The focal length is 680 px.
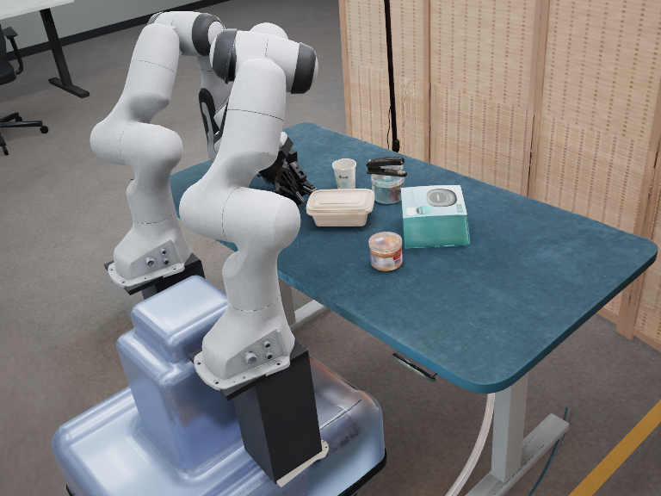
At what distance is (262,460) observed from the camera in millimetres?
1621

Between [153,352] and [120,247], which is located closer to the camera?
[153,352]

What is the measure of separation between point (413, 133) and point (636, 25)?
3.653ft

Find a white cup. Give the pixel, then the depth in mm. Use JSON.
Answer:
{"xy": [343, 170], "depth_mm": 2041}

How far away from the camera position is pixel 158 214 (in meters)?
1.735

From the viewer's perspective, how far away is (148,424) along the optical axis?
5.784ft

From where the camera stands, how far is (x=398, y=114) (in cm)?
298.9

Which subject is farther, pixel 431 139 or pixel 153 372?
pixel 431 139

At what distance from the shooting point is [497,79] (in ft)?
8.365

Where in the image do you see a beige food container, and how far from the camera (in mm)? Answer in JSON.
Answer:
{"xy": [327, 218], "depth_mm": 1907}

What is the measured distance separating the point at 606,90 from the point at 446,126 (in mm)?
761

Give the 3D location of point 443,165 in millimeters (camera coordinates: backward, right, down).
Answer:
(-2939, 486, -353)

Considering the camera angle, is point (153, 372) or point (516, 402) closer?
point (153, 372)

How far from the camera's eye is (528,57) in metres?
2.413

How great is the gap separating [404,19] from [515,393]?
63.98 inches

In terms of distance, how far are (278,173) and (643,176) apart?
117.9 centimetres

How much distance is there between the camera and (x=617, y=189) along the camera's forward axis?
90.41 inches

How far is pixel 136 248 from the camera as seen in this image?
175.1cm

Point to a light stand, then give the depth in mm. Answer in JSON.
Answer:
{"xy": [394, 145], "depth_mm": 2707}

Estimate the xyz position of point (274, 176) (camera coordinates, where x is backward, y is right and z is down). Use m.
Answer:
(-1.880, -0.155, -0.195)

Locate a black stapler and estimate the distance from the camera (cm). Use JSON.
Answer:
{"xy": [389, 168], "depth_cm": 200.2}
